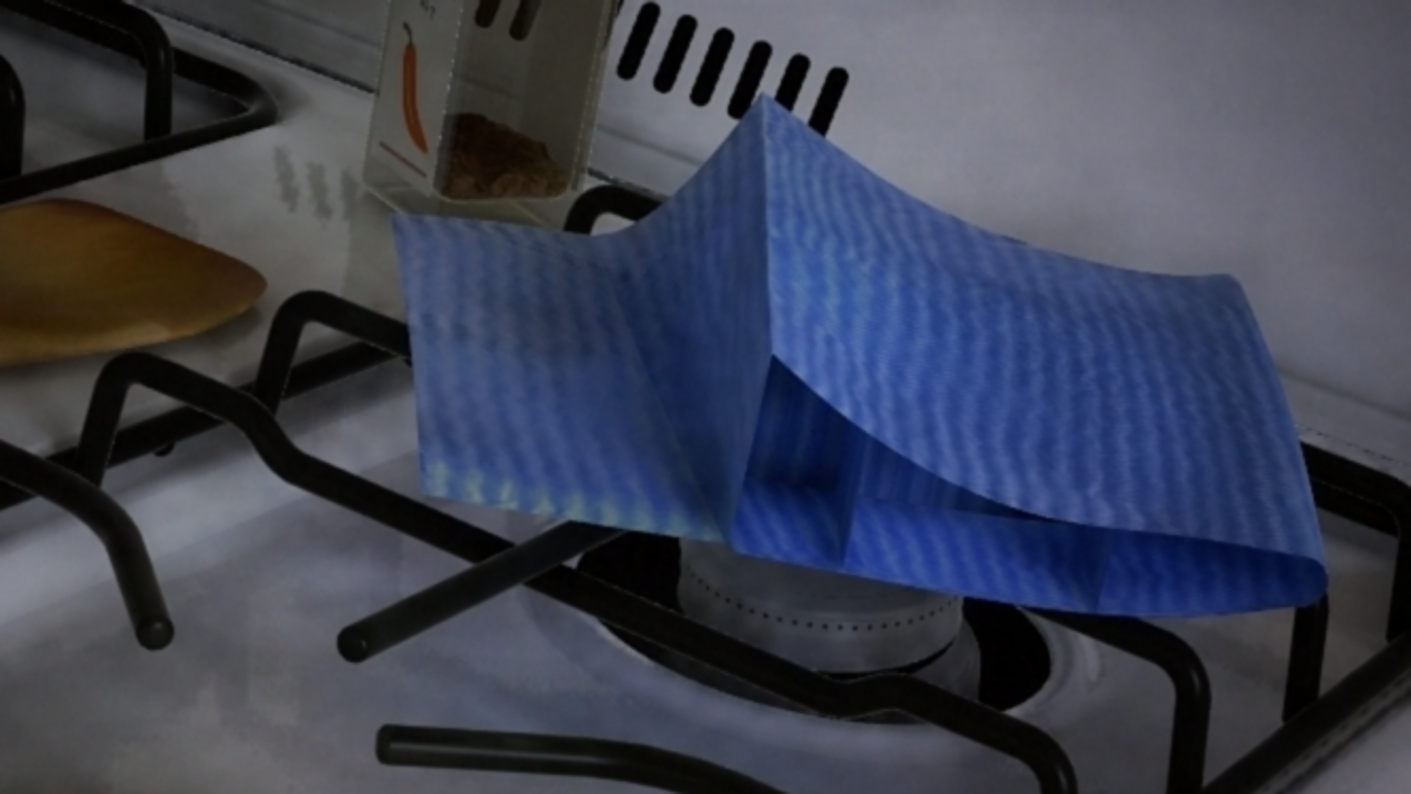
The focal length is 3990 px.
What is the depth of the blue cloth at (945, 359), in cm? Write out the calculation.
Physical size: about 18.9 cm
Endpoints: (396, 256), (1293, 425)
Size in pixels = sqrt((1293 - 396)^2 + (425 - 256)^2) = 913 px
Depth = focal length * physical size / size in pixels = 3990 * 18.9 / 913 = 82.6 cm
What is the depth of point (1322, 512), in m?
0.897
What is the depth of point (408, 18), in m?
0.936
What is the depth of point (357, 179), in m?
0.969
